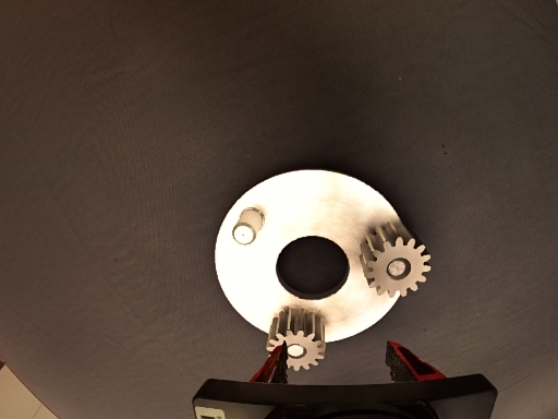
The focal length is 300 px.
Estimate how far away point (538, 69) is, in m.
0.144
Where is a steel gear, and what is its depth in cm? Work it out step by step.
Pixel: (374, 258)
Endpoints: (377, 225), (408, 287)
Apparent size = sqrt((408 - 377)**2 + (287 - 225)**2) = 69 px
True size ~ 4.4 cm
Distance from the camera = focal length * true size / apparent size = 300 * 4.4 / 69 = 19.1 cm
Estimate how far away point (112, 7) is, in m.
0.125
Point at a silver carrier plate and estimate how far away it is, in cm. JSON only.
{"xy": [257, 285], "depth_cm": 20.9}
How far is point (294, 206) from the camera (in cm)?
18.4
